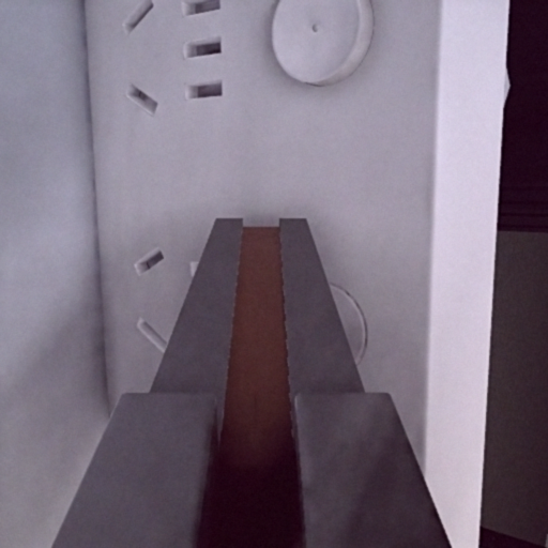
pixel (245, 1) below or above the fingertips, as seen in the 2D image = above
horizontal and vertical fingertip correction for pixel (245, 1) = left 0.2 centimeters, up 3.5 centimeters
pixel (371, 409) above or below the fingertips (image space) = below
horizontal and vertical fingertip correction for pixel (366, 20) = right 1.4 centimeters, up 3.3 centimeters
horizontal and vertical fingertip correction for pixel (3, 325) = left 4.4 centimeters, down 1.5 centimeters
